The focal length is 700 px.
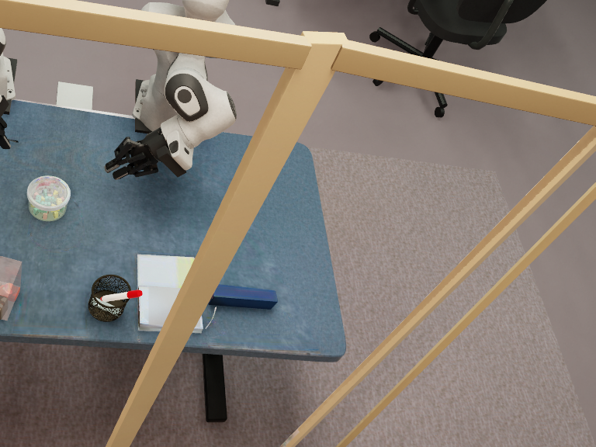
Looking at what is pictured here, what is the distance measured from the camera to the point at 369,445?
249.9 cm

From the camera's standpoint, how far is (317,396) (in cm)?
254.2

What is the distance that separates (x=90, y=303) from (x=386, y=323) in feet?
4.846

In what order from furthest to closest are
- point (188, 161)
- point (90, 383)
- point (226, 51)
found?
point (90, 383)
point (188, 161)
point (226, 51)

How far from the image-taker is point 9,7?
0.645 metres

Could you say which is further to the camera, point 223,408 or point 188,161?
point 223,408

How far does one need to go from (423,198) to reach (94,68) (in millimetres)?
1614

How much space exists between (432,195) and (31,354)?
6.363 ft

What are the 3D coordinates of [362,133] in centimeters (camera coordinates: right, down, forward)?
(31.5, -44.4, 345.5)

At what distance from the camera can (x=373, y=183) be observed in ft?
10.751

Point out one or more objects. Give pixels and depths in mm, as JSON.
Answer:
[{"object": "black mesh pen holder", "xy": [109, 316], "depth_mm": 1635}, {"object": "dark blue box", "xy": [254, 299], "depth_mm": 1735}]

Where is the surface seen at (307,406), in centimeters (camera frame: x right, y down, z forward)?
(3.5, 65.2, 250.8)

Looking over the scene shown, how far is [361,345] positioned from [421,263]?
0.551 m

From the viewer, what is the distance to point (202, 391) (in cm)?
240.8

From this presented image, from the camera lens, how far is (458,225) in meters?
3.303

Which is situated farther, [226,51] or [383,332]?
[383,332]

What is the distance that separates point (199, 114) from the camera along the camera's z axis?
63.93 inches

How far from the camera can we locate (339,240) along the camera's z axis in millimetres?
3007
